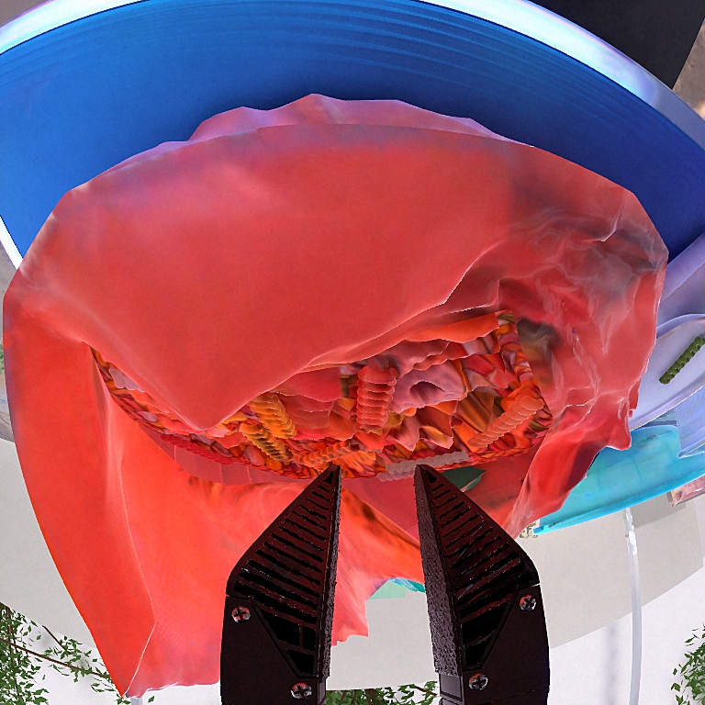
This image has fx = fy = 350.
At what distance from the camera does the greyish spiral snack stick @ column 435, row 462 appear, in cm? Answer: 21.2 cm
Do you think the red plastic bag @ column 140, row 541 or the orange snack stick @ column 496, row 428 is closer to the camera? Answer: The red plastic bag
Is the dark red strip @ column 163, row 437 more in the foreground than the spot at pixel column 90, row 369? True or false? Answer: False
Please report the distance between the lens and the spot at pixel column 433, row 453. Use cm. Answer: 22.1 cm
Would the spot at pixel column 222, row 668 be more than 4 cm from the camera in this shot? True or false? Answer: True
How far off is the spot at pixel column 456, row 304 from whoever took this picture, in cm? Answer: 8.2 cm
